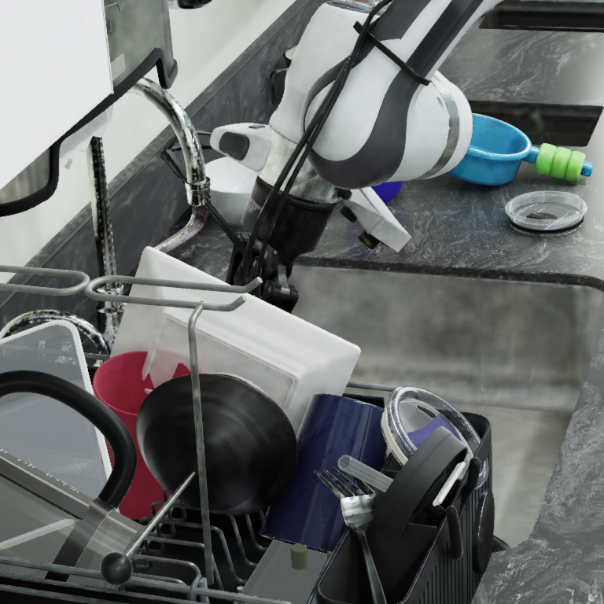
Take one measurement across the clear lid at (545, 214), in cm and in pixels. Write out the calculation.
Physical size ≈ 8.4 cm
Opposite edges: (507, 214), (584, 214)
Apparent size = 584 − 507 = 77 px
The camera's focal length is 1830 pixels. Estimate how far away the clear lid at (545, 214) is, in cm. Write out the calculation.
Distance from the camera = focal length × physical size / apparent size = 1830 × 8.4 / 77 = 199.6 cm
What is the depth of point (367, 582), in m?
1.234
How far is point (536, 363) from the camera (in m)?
1.953
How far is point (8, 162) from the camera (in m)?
0.987
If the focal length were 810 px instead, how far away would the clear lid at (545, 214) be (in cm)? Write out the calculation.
Distance from the camera = focal length × physical size / apparent size = 810 × 8.4 / 77 = 88.4 cm
